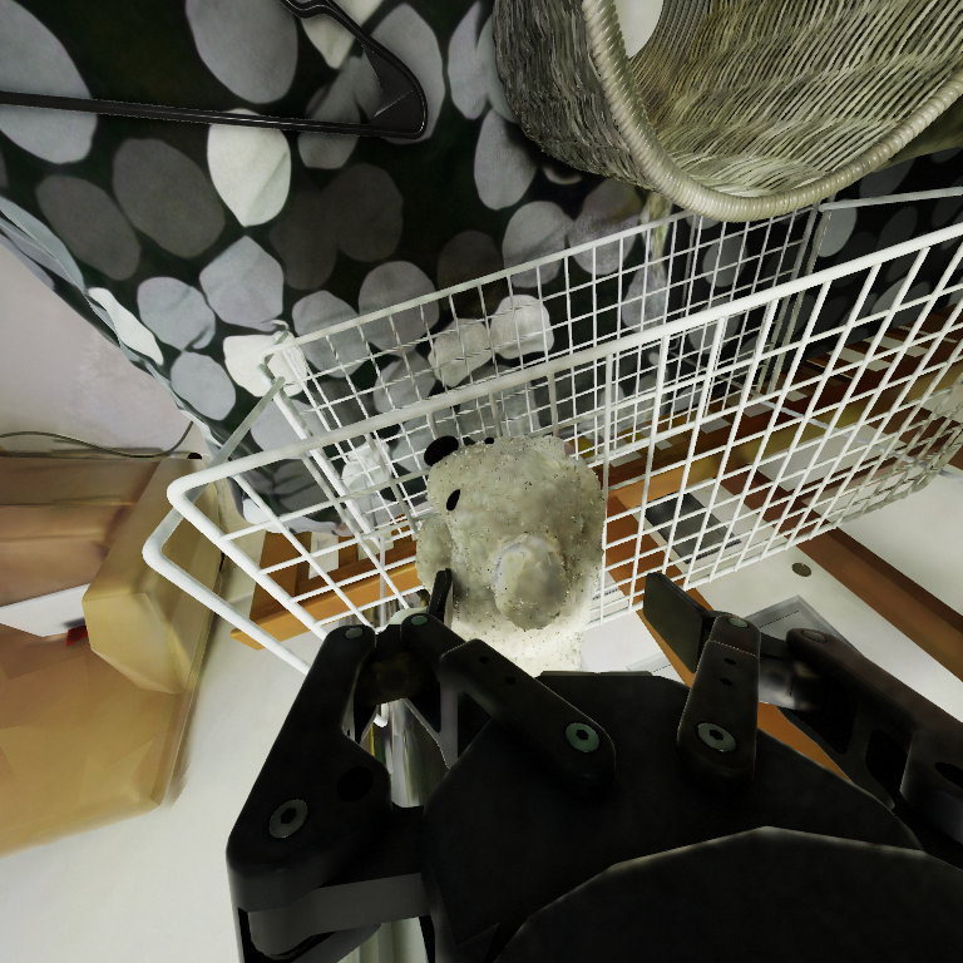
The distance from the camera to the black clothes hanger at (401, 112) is three hundred twelve millimetres.
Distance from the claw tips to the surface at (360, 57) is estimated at four hundred thirty-nine millimetres.
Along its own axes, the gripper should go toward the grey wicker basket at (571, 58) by seventeen millimetres right and two hundred sixty-one millimetres up.
